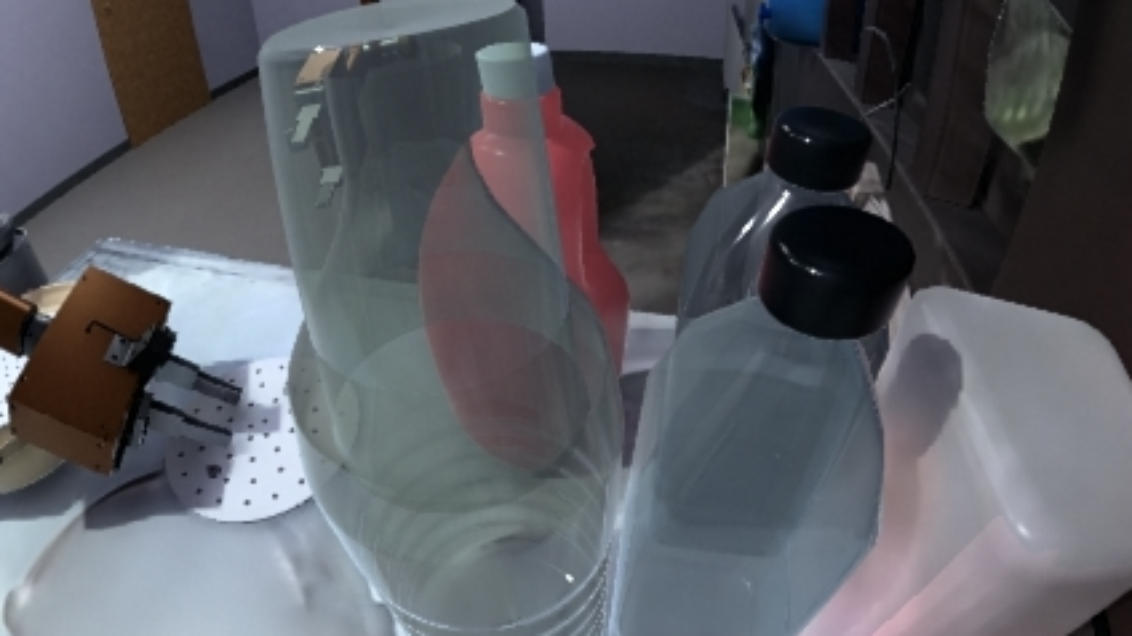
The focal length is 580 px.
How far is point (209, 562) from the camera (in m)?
0.307
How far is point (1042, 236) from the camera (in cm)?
23.4
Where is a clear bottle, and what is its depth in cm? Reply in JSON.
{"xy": [751, 493], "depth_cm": 13.8}
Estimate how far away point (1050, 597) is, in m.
0.098
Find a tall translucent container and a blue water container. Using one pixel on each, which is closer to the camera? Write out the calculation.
Tall translucent container: pixel (388, 279), depth ≈ 10.7 cm
Blue water container: pixel (799, 12), depth ≈ 79.0 cm
Compare the depths: 10.7 < 79.0
Closer to the camera: tall translucent container
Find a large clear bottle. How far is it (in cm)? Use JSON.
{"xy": [529, 450], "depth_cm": 12.8}
